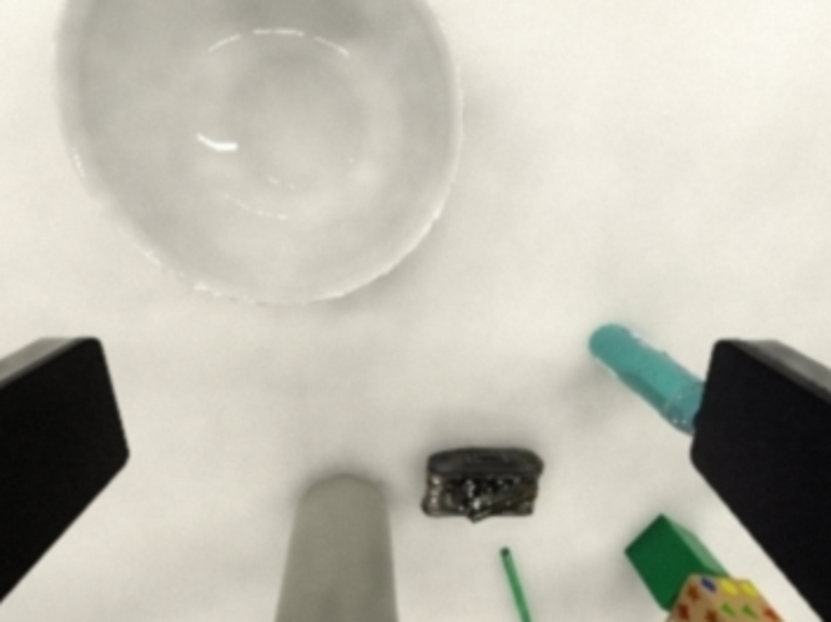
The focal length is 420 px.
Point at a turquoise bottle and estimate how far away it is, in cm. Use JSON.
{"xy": [618, 355], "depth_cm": 27.3}
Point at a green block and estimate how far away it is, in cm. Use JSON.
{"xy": [672, 559], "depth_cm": 34.0}
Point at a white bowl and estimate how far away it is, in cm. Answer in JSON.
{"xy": [341, 80], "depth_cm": 22.7}
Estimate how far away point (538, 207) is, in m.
0.272
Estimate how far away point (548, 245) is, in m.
0.281
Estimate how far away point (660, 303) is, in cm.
30.6
